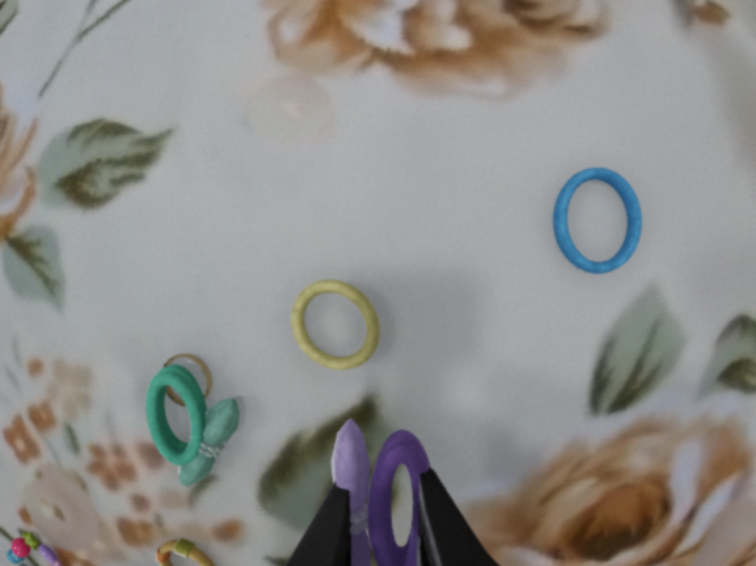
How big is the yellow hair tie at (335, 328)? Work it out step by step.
Real span ≈ 3.1 cm
Edge pixels: (335, 280), (335, 369)
Apparent span = 369 - 280 = 89 px
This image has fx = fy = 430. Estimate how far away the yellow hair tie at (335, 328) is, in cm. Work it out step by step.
Depth = focal length × real span / apparent span = 430 × 3.1 / 89 = 15.0 cm
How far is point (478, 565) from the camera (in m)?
0.050
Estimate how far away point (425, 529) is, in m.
0.068
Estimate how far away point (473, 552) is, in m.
0.054
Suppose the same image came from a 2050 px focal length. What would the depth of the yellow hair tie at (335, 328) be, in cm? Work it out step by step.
Depth = focal length × real span / apparent span = 2050 × 3.1 / 89 = 71.4 cm
